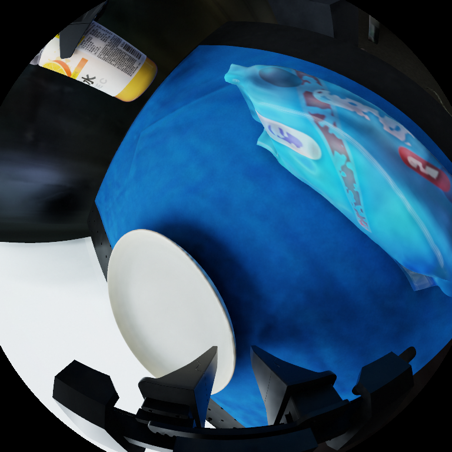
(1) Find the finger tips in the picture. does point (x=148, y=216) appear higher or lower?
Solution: higher
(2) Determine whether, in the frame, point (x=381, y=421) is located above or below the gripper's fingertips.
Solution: below
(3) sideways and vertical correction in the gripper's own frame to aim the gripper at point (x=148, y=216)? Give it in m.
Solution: left: 0.10 m, up: 0.11 m
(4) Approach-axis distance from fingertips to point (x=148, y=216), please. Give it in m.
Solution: 0.07 m
